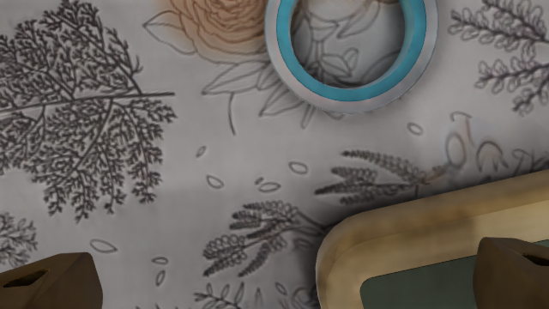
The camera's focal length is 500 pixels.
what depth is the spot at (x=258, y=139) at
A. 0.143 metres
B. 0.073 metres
A. 0.143 metres
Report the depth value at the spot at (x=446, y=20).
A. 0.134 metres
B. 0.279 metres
A. 0.134 metres
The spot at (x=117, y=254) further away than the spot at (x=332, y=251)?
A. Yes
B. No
A. Yes
